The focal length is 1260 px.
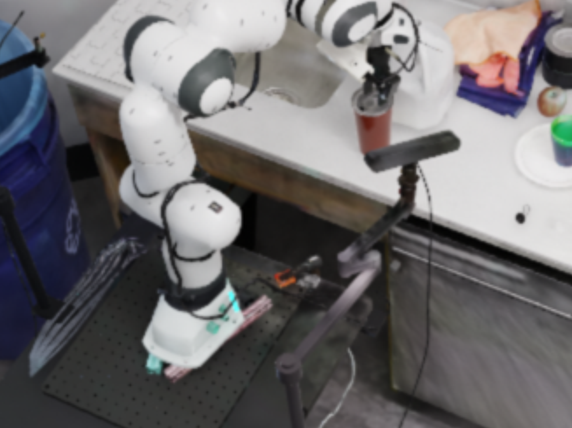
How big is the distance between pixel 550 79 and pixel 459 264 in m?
0.481

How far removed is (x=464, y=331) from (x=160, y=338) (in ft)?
2.448

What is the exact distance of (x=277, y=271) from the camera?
2728mm

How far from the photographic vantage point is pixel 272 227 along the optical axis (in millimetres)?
3770

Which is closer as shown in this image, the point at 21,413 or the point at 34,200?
the point at 21,413

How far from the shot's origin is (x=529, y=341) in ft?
9.099

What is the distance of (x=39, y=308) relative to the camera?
2706 mm

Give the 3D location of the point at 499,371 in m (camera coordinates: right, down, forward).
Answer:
(0.502, 0.370, 2.929)

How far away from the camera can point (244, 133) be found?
9.239 feet

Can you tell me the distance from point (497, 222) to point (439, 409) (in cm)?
88.6

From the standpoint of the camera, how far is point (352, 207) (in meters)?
2.801

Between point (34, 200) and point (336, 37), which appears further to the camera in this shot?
point (34, 200)

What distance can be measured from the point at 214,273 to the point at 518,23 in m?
0.933

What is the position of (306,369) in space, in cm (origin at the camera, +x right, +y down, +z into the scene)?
(4.3, 31.8, 255.9)

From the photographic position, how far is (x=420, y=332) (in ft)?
9.797

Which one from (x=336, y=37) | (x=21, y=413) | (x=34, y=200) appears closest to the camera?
(x=336, y=37)

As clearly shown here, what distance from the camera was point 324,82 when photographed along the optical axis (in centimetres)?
311.2
